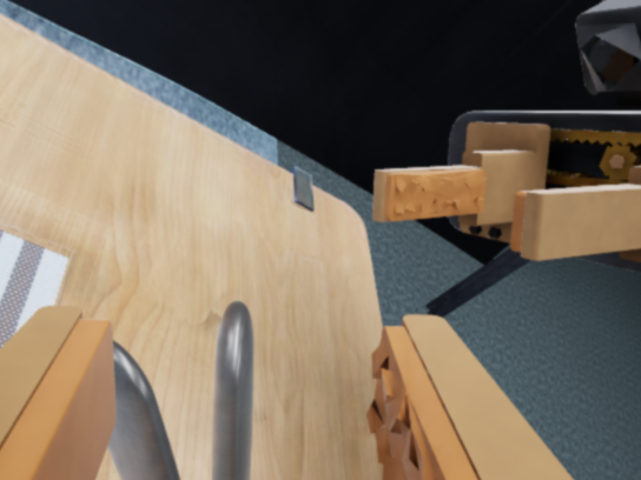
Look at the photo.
Q1. From the camera's point of view, is pixel [186, 417] or the silver knife at pixel [235, 386] farther away?
A1. pixel [186, 417]

Q2. Could you check which is nearer to the camera, pixel [8, 77] or pixel [362, 332]?
A2. pixel [8, 77]

Q3. Quick one: pixel [351, 141] nearer the lens than pixel [151, 265]?
A3. No

Q4. What distance separates pixel [433, 273] from the camera? Use metres.
A4. 1.937

Q5. What is the true 3D distance from pixel [186, 417] to the silver knife at pixel [235, 386]? Use metres.
A5. 0.258

Q6. What depth does the camera see pixel [476, 275] at? Use metres.
A6. 1.694

